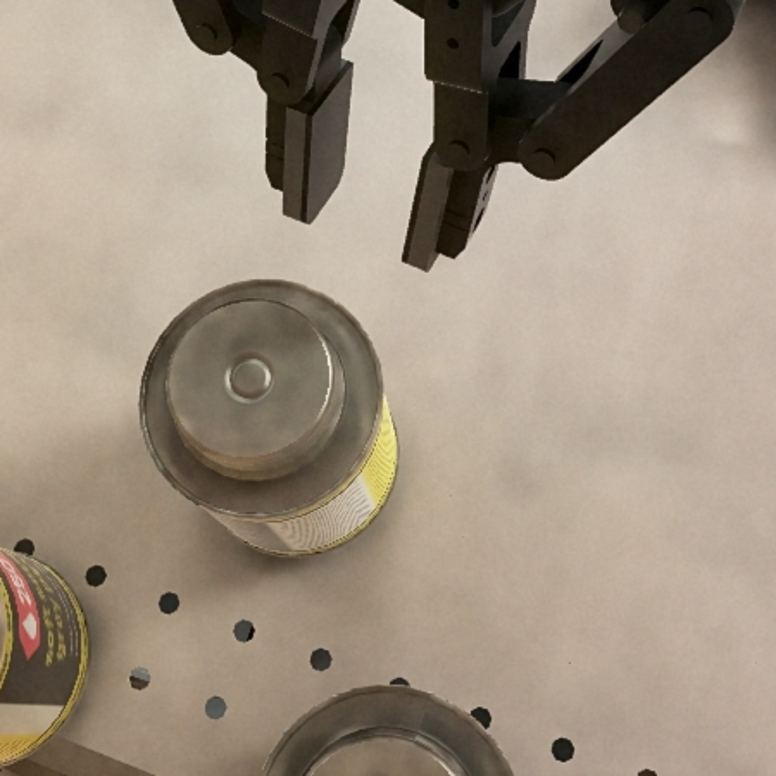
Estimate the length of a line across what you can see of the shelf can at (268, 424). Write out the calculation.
Actual span ≈ 6.4 cm
Edges: (202, 508), (354, 318)
Apparent span = √((354 - 202)² + (508 - 318)²) = 243 px
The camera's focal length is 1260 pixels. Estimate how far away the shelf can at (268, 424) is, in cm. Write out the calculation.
Depth = focal length × actual span / apparent span = 1260 × 6.4 / 243 = 33.2 cm
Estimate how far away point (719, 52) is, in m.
0.443
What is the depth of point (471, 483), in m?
0.400
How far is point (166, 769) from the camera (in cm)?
37.9
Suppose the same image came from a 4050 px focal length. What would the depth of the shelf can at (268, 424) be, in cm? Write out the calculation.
Depth = focal length × actual span / apparent span = 4050 × 6.4 / 243 = 106.7 cm
